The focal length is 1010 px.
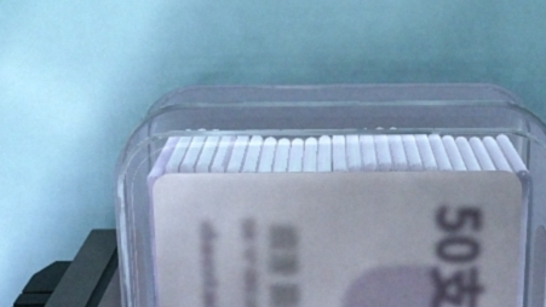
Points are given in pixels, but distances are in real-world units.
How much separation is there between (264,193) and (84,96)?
0.05 m

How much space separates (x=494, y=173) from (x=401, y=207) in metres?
0.01

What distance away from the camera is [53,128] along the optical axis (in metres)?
0.17

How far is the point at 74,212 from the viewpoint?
6.76 inches

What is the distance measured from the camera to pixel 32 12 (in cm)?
16.2

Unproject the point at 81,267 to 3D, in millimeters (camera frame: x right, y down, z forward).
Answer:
(-26, 15, 138)

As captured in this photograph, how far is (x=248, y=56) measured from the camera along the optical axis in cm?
16.2

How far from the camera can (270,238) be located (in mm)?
133

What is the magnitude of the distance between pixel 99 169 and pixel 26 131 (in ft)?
0.04

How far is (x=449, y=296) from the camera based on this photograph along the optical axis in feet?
0.44

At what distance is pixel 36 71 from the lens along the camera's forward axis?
16.5 centimetres

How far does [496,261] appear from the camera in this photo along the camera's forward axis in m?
0.13

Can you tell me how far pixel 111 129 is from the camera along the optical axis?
0.17 m

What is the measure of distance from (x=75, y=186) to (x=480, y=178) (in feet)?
0.24

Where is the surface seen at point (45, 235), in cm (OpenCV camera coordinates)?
(-3.8, 1.4, 17.3)

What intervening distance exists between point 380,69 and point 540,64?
0.03 metres

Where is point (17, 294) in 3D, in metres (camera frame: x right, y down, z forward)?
(-0.044, 0.024, 0.177)
